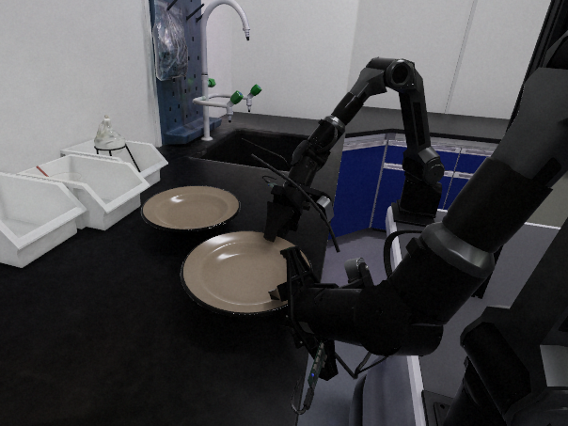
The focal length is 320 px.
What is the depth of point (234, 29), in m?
1.936
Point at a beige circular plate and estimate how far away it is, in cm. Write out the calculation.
Position in the image: (203, 210)
Endpoints: (141, 211), (238, 211)
Size in pixels = 238 − 141 = 97 px
True size ≈ 22.0 cm
Depth = focal length × true size / size in pixels = 320 × 22.0 / 97 = 72.6 cm
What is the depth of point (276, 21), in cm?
186.1
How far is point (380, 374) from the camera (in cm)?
93.0
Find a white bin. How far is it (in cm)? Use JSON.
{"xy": [106, 178], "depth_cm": 85.3}
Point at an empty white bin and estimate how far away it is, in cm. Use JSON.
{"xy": [27, 204], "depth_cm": 73.3}
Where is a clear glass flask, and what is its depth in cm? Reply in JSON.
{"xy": [114, 142], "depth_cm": 90.3}
